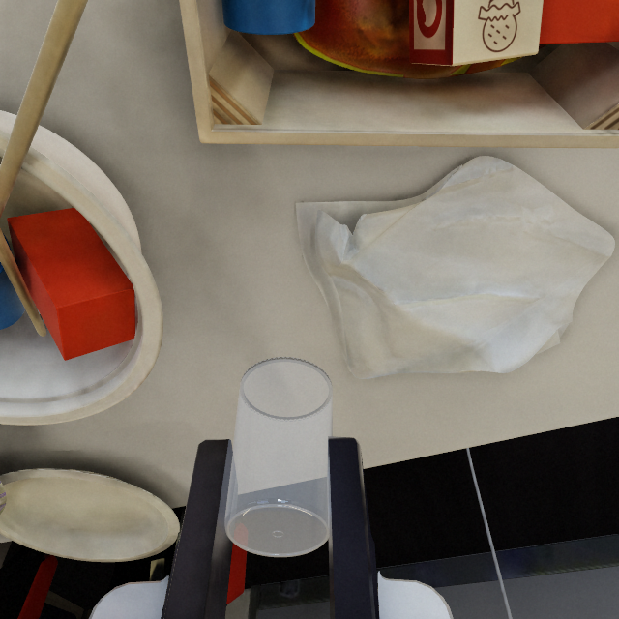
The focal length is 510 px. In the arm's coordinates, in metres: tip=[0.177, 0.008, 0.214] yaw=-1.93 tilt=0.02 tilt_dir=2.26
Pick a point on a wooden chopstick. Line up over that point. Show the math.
Wooden chopstick: pixel (44, 62)
Spot straight below the gripper: (298, 167)
Gap right in the picture ≈ -0.045 m
Gap up in the picture ≈ 0.070 m
Picture right, in the arm's axes = (cos(yaw), sin(yaw)) = (cos(-1.93), sin(-1.93)) = (-0.352, -0.936)
Picture up, in the arm's axes = (-sin(yaw), cos(yaw)) = (0.936, -0.352)
Move = gap right × picture right + gap up × picture up = -0.045 × (-0.352, -0.936) + 0.070 × (0.936, -0.352) = (0.081, 0.017) m
Goal = tip + move = (0.177, 0.008) + (0.081, 0.017) = (0.258, 0.025) m
Distance to move = √(0.081² + 0.017²) = 0.083 m
Already lined up (within 0.02 m)? 0.083 ≥ 0.02, so no
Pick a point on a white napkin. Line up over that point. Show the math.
White napkin: pixel (451, 294)
Spot straight below the gripper: (298, 167)
Gap right in the picture ≈ 0.074 m
Gap up in the picture ≈ -0.061 m
Picture right, in the arm's axes = (cos(yaw), sin(yaw)) = (cos(-1.93), sin(-1.93)) = (-0.352, -0.936)
Picture up, in the arm's axes = (-sin(yaw), cos(yaw)) = (0.936, -0.352)
Move = gap right × picture right + gap up × picture up = 0.074 × (-0.352, -0.936) + (-0.061) × (0.936, -0.352) = (-0.083, -0.048) m
Goal = tip + move = (0.177, 0.008) + (-0.083, -0.048) = (0.094, -0.040) m
Distance to move = √((-0.083)² + (-0.048)²) = 0.096 m
Already lined up (within 0.02 m)? 0.096 ≥ 0.02, so no
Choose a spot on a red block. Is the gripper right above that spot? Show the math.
Red block: pixel (76, 305)
Spot straight below the gripper: (298, 167)
Gap right in the picture ≈ -0.080 m
Gap up in the picture ≈ -0.024 m
Picture right, in the arm's axes = (cos(yaw), sin(yaw)) = (cos(-1.93), sin(-1.93)) = (-0.352, -0.936)
Picture up, in the arm's axes = (-sin(yaw), cos(yaw)) = (0.936, -0.352)
Move = gap right × picture right + gap up × picture up = -0.080 × (-0.352, -0.936) + (-0.024) × (0.936, -0.352) = (0.006, 0.083) m
Goal = tip + move = (0.177, 0.008) + (0.006, 0.083) = (0.183, 0.091) m
Distance to move = √(0.006² + 0.083²) = 0.083 m
Lined up (within 0.02 m)? 0.083 ≥ 0.02, so no
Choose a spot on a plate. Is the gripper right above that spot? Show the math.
Plate: pixel (75, 506)
Spot straight below the gripper: (298, 167)
Gap right in the picture ≈ -0.181 m
Gap up in the picture ≈ -0.291 m
Picture right, in the arm's axes = (cos(yaw), sin(yaw)) = (cos(-1.93), sin(-1.93)) = (-0.352, -0.936)
Picture up, in the arm's axes = (-sin(yaw), cos(yaw)) = (0.936, -0.352)
Move = gap right × picture right + gap up × picture up = -0.181 × (-0.352, -0.936) + (-0.291) × (0.936, -0.352) = (-0.209, 0.272) m
Goal = tip + move = (0.177, 0.008) + (-0.209, 0.272) = (-0.032, 0.280) m
Distance to move = √((-0.209)² + 0.272²) = 0.343 m
Lined up (within 0.02 m)? 0.343 ≥ 0.02, so no
